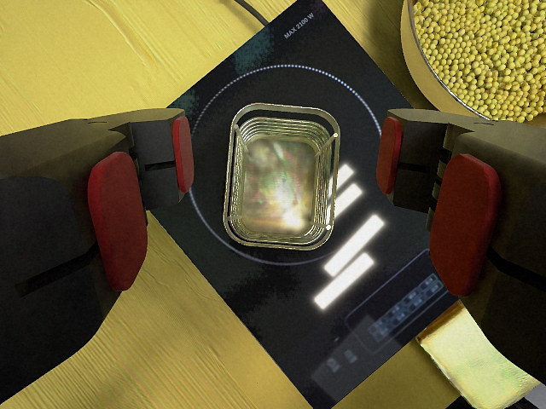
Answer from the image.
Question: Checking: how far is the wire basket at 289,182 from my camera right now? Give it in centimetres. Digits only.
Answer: 30.0

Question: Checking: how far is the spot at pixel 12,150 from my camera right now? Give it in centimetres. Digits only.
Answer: 6.9

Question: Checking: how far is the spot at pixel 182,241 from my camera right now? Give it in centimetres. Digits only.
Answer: 31.1

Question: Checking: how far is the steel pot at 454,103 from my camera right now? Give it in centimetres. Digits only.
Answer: 30.9

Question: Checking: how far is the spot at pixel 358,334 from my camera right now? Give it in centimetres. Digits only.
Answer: 31.0

